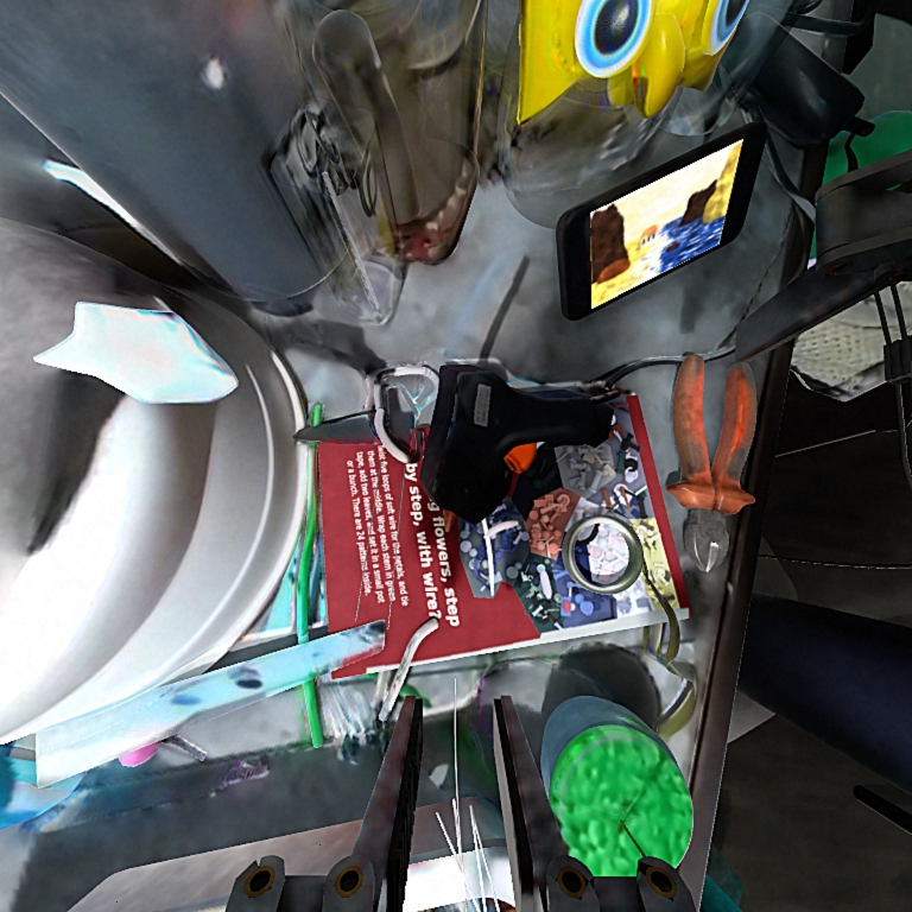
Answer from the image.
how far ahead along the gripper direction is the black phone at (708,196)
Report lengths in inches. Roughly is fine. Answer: The gripper's remaining advance to be level with the black phone at (708,196) is 4 inches.
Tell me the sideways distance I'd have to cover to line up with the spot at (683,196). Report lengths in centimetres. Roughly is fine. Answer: The TCP must translate sideways to align with the spot at (683,196), by 16 centimetres right.
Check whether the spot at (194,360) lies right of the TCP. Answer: No.
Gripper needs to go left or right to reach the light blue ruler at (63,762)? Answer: Relative to the end effector, the light blue ruler at (63,762) falls on the left.
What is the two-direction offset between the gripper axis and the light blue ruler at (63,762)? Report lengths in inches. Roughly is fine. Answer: To center the light blue ruler at (63,762) on the tool axis, the gripper moves 9 inches left and 3 inches down.
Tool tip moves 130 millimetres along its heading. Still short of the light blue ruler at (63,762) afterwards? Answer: No.
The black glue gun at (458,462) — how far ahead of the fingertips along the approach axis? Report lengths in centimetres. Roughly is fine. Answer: The forward offset of the black glue gun at (458,462) from the gripper's fingertips along the approach axis is 8 centimetres.
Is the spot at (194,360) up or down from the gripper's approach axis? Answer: In gripper coordinates, pointing straight at the spot at (194,360) requires the gripper to move up.
